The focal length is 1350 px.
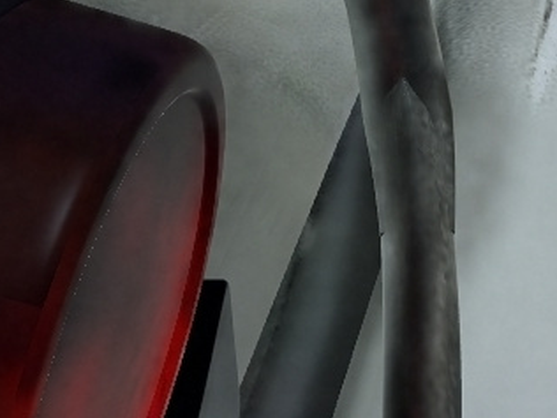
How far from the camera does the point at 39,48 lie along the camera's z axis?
7.6 cm

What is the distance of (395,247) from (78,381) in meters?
0.079

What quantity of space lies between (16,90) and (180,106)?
0.048ft

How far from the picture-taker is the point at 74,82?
7.4cm

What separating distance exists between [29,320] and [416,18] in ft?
0.310

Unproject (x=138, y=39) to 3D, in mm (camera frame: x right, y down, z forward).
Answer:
(-8, -10, 80)

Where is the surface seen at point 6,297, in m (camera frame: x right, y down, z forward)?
(-0.013, 0.004, 0.068)

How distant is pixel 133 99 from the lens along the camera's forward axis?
0.074 m

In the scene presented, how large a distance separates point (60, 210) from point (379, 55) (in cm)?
9.1

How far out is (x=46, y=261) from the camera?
6.8 centimetres

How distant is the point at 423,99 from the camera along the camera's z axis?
15.6 centimetres

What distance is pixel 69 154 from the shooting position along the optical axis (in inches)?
2.79

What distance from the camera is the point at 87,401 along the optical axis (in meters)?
0.083

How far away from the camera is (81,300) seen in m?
0.076

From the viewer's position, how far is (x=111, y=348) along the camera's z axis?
86 mm

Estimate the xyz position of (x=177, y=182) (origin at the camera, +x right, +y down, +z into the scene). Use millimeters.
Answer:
(-7, -2, 91)
